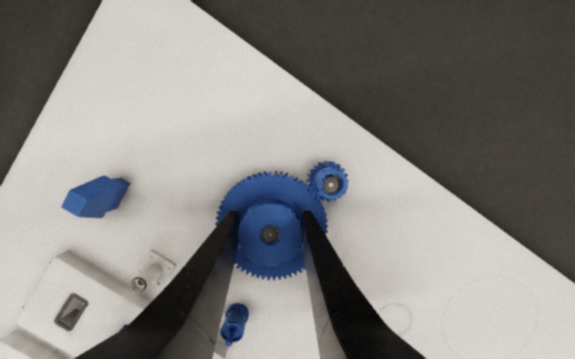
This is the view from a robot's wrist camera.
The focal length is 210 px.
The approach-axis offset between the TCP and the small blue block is 5 millimeters.
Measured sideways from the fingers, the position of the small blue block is 82 millimeters left.
